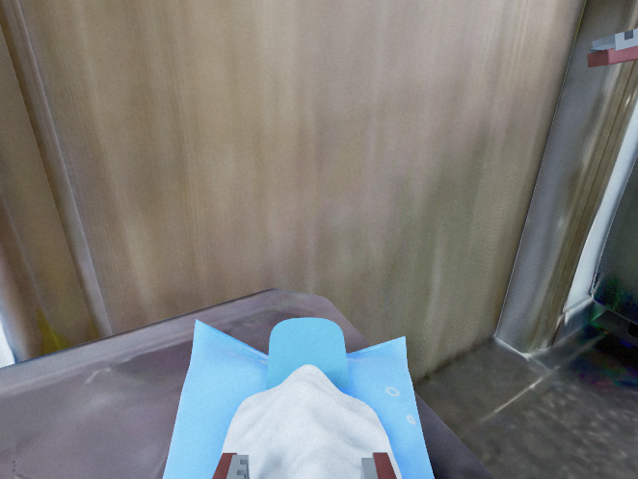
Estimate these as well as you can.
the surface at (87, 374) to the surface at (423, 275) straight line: 625mm
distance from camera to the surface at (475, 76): 663mm
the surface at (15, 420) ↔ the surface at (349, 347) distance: 178mm
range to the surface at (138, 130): 425mm
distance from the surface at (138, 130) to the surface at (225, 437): 344mm
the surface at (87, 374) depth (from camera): 253mm
